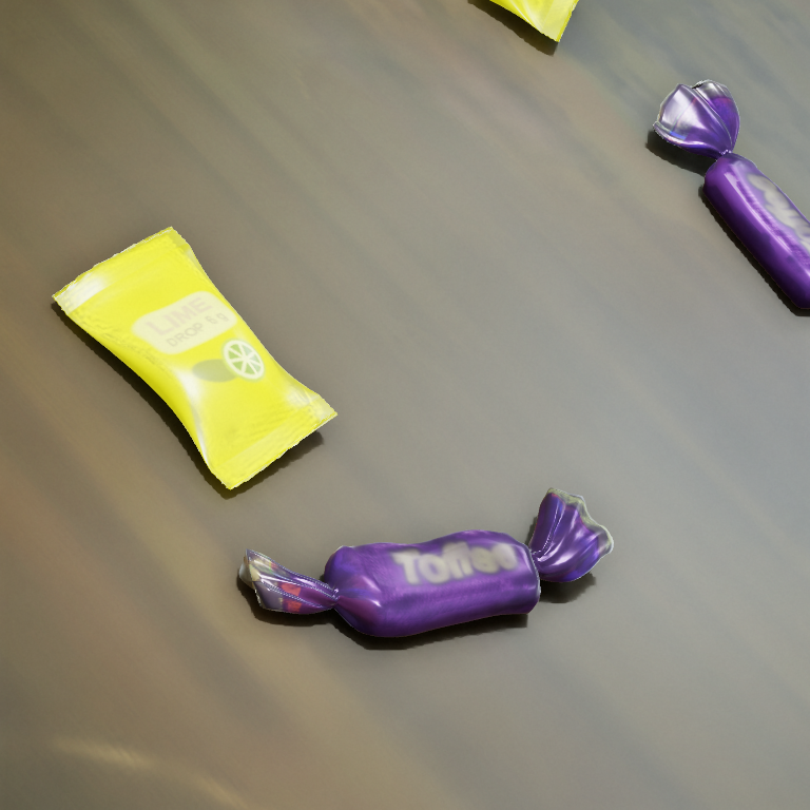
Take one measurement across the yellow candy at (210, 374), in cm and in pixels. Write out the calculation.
True size ≈ 6.0 cm
Edge pixels: (109, 258), (282, 455)
Apparent size = √((282 - 109)² + (455 - 258)²) = 262 px
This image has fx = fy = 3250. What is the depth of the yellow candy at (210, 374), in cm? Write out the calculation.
Distance = focal length · true size / apparent size = 3250 · 6.0 / 262 = 74.4 cm
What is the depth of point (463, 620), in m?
0.70
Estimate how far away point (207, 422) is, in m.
0.70
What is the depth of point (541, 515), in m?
0.73
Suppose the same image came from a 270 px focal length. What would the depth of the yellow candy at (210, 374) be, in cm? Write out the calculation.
Distance = focal length · true size / apparent size = 270 · 6.0 / 262 = 6.2 cm
